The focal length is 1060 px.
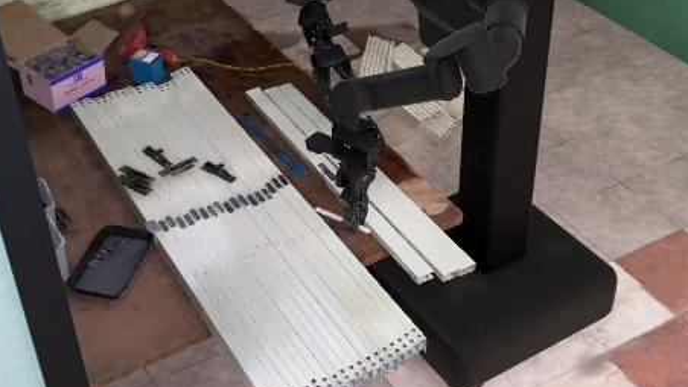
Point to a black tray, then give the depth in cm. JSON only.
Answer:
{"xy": [86, 279], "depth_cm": 233.2}

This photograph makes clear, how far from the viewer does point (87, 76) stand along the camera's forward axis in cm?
286.0

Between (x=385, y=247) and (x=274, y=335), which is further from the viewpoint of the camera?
(x=385, y=247)

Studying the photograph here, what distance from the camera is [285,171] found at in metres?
2.618

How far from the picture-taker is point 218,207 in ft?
8.175

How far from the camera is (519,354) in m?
3.024

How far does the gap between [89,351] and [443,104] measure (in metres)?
2.291

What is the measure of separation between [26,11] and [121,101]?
0.441 meters

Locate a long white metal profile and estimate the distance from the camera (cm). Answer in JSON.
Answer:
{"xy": [195, 259], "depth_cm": 231.8}

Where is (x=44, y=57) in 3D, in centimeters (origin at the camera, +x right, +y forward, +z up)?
(-81.9, 287.3, 37.3)

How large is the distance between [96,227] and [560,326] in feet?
4.493

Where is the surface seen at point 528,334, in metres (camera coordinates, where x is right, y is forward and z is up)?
(0.513, 2.994, -0.390)

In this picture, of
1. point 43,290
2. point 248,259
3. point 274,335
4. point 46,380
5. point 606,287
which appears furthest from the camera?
point 606,287

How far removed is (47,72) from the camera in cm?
281.0

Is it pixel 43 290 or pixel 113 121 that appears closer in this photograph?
pixel 43 290

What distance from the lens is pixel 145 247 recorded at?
2409 millimetres

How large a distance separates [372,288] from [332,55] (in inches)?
27.54

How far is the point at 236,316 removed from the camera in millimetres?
2184

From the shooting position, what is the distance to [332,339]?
2130 mm
